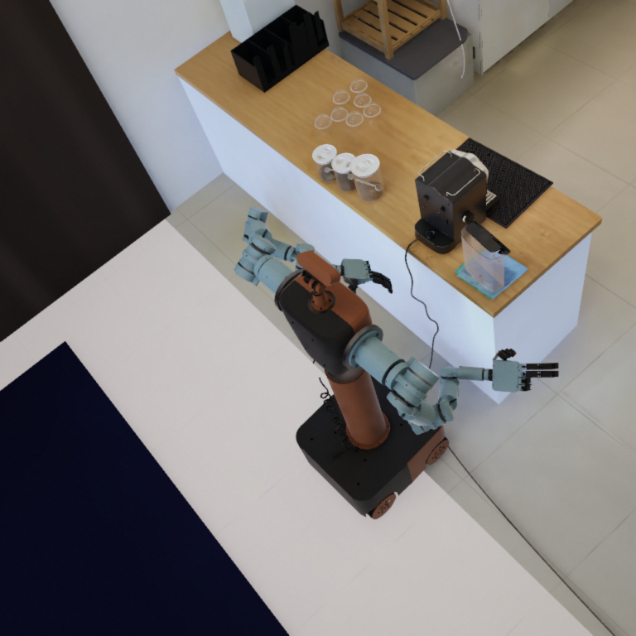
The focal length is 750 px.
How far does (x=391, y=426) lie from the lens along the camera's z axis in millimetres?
3211

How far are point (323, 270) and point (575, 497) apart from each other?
1.696 meters

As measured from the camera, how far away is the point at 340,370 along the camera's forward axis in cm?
251.5

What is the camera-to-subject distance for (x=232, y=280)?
4185 millimetres

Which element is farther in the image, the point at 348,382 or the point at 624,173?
the point at 624,173

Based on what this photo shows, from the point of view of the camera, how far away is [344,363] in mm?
2365

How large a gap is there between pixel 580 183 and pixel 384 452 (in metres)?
1.946

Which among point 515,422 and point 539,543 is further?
point 515,422

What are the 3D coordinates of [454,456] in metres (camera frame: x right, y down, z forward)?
(0.617, 0.629, 3.377)

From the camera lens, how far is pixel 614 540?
10.004ft

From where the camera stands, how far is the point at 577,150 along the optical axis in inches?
164.23

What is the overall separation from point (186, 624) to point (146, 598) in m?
0.234

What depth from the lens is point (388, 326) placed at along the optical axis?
3.813 meters

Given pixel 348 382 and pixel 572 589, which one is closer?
pixel 348 382

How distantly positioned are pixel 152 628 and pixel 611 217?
3.000 metres

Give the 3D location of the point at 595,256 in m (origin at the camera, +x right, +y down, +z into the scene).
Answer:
(1.410, -0.313, 3.782)

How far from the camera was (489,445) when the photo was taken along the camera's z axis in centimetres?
337.2
